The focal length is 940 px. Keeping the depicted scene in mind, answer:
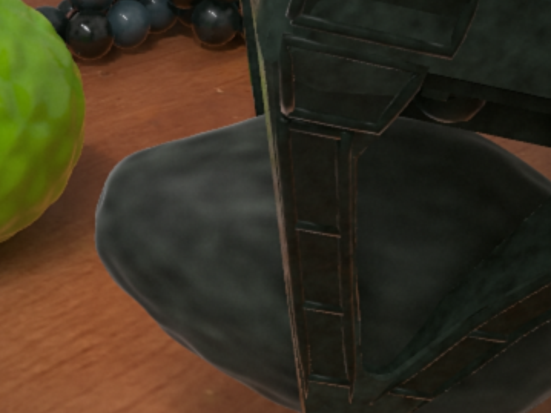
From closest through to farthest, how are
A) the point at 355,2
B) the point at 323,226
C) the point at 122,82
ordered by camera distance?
the point at 355,2
the point at 323,226
the point at 122,82

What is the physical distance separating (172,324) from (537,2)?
8.5cm

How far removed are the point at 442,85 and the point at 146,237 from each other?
64 millimetres

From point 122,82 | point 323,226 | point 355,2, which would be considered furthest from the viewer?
point 122,82

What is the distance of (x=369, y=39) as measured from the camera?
0.10 meters

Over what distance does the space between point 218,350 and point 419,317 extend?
0.03 metres

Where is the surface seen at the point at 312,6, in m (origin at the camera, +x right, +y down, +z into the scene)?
(0.004, -0.020, 0.095)

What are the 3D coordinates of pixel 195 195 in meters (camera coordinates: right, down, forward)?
(-0.013, -0.002, 0.150)

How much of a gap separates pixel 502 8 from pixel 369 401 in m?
0.07

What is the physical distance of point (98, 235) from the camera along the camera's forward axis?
0.16m

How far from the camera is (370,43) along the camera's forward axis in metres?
0.10

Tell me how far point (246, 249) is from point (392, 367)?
29 mm

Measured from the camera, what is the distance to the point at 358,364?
0.14m

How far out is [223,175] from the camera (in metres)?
0.15

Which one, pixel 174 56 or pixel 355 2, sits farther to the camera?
pixel 174 56

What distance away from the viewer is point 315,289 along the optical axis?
0.426ft

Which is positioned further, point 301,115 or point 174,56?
point 174,56

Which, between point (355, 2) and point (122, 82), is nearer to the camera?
point (355, 2)

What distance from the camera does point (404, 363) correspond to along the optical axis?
14.2 centimetres

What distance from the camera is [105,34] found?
0.35m

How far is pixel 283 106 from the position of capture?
0.10 metres

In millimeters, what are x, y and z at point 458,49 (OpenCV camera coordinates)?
(19, -16, 98)

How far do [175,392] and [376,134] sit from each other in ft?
0.43
